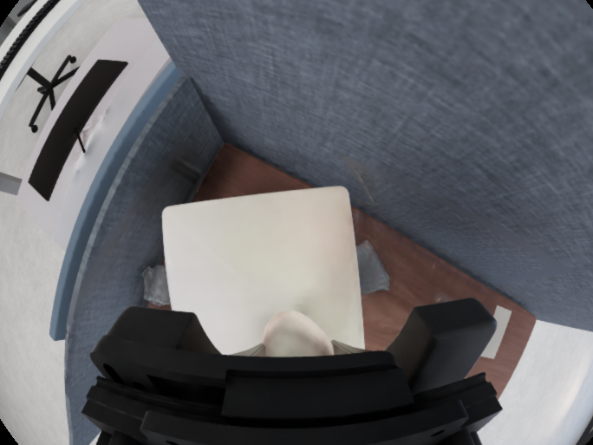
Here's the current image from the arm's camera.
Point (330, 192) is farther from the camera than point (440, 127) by 78mm.
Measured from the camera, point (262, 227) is 178mm away.
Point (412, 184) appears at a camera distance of 175mm.
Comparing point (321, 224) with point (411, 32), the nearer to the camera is point (411, 32).
